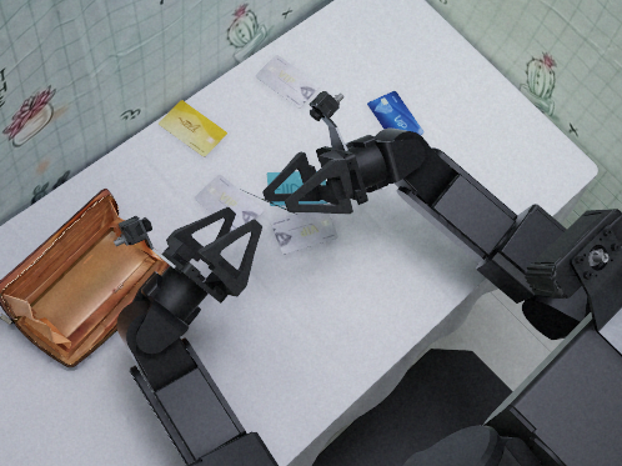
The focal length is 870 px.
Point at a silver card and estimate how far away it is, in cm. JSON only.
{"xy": [274, 70], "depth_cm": 133.4}
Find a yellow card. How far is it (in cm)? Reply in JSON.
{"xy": [191, 120], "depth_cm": 127.8}
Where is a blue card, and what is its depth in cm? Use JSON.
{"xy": [391, 118], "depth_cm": 134.4}
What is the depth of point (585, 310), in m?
1.139
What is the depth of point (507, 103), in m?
1.398
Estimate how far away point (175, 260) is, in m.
1.030
